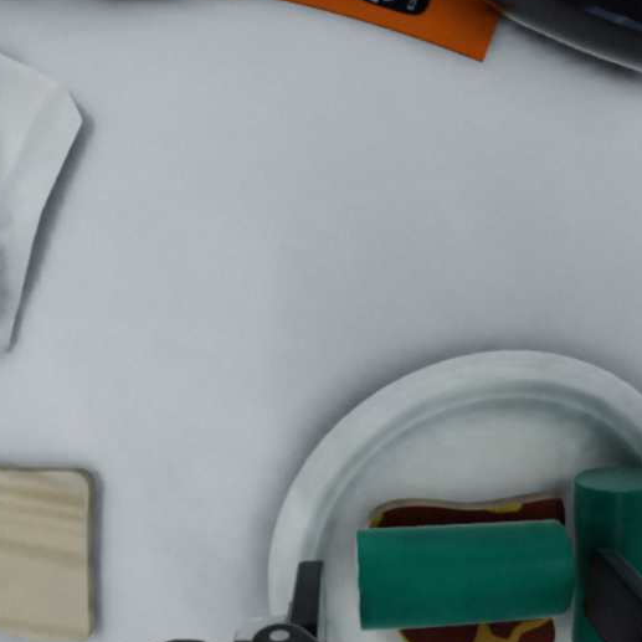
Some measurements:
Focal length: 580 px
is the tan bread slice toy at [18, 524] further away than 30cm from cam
no
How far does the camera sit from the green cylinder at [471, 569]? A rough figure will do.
about 14cm
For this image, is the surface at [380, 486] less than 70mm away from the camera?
no
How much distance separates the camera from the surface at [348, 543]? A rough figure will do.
about 18cm
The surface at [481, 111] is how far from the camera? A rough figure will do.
about 18cm
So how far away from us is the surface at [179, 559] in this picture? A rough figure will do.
about 18cm
